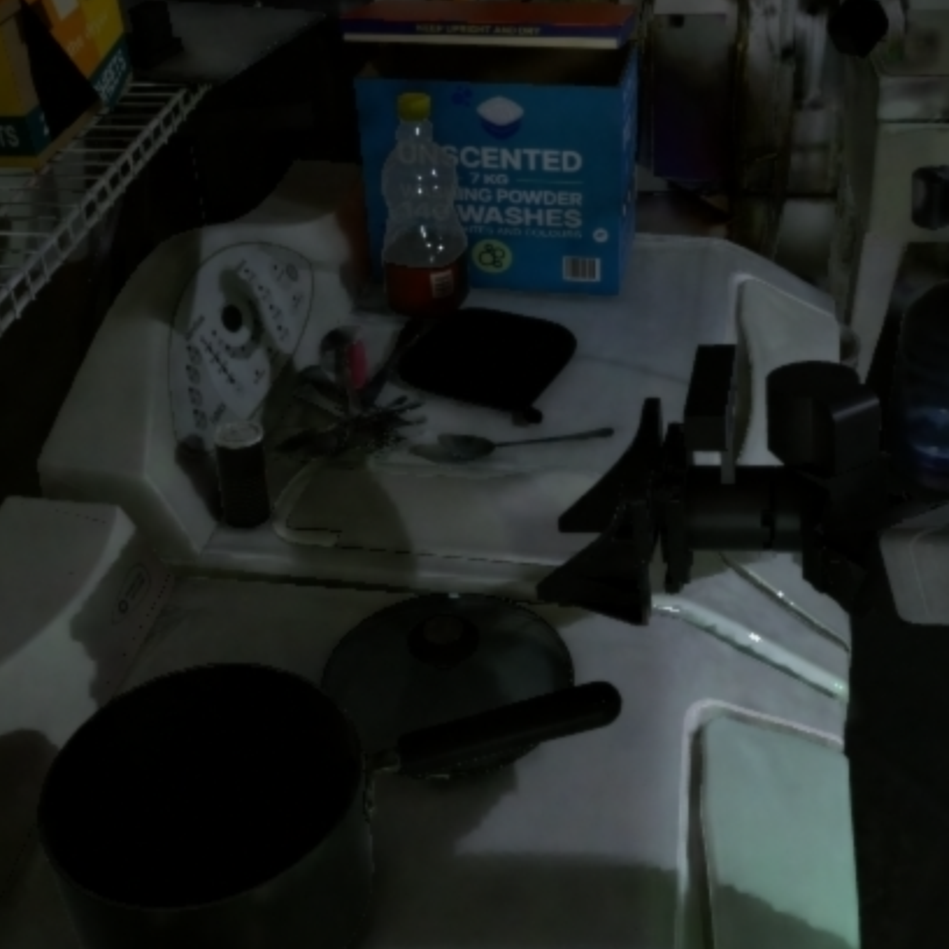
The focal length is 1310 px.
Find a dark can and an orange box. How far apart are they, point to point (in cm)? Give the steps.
Dark can: at (231, 447), depth ≈ 110.0 cm
Orange box: at (45, 66), depth ≈ 103.9 cm
Offset in the image plane ≈ 33.1 cm
Depth offset = 110.0 − 103.9 = 6.1 cm
Straight-line distance = √(offset in the image plane² + depth offset²) = √(33.1² + 6.1²) = 33.7 cm
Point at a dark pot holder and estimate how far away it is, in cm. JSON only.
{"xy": [454, 352], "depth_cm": 137.2}
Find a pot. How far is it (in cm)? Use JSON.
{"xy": [263, 794], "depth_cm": 90.0}
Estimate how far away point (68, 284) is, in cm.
167.7
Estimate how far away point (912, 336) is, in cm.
253.8
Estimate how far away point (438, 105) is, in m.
1.405
